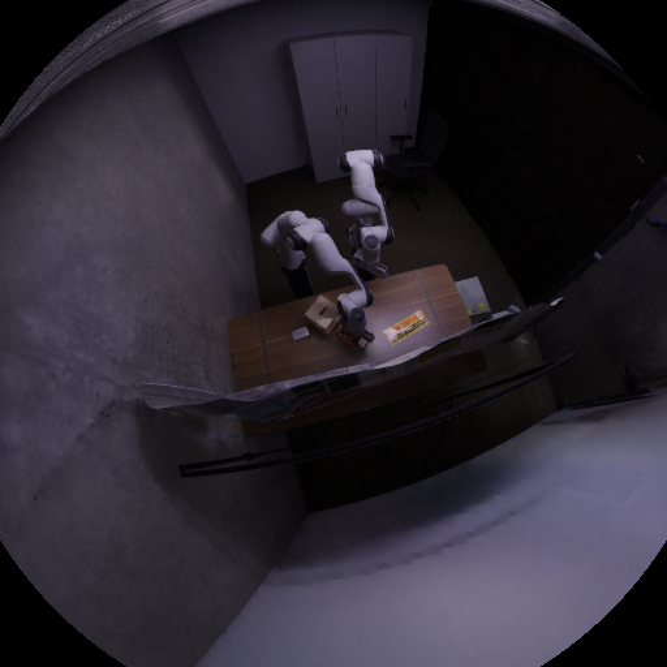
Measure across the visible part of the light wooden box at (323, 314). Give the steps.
Actual span ≈ 19.1 cm
Opposite edges: (311, 305), (337, 324)
Span in pixels = √((337 − 311)² + (324 − 305)²) = 32 px
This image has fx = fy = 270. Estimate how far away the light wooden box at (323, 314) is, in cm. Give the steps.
Distance = focal length × actual span / span in pixels = 270 × 19.1 / 32 = 161.2 cm
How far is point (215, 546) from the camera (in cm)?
75.7
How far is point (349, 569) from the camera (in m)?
0.941
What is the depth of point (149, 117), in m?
0.937
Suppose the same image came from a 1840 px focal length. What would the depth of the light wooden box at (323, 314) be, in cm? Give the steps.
Distance = focal length × actual span / span in pixels = 1840 × 19.1 / 32 = 1098.2 cm
